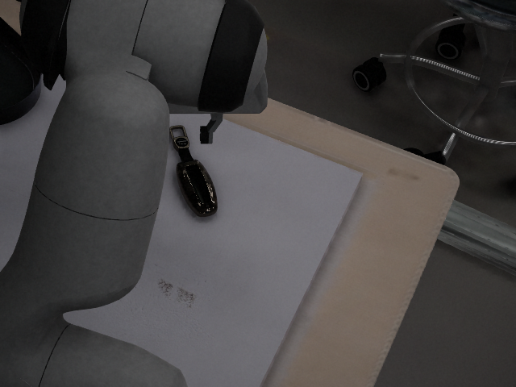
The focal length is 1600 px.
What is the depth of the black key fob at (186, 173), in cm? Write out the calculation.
Physical span ≈ 3.9 cm
Edges: (176, 178), (203, 165)
Span in pixels = √((203 - 176)² + (178 - 165)²) = 30 px
Distance from the camera = focal length · physical span / span in pixels = 1600 · 3.9 / 30 = 208.0 cm
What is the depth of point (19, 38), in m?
2.17
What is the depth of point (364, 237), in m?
2.09
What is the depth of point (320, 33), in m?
3.21
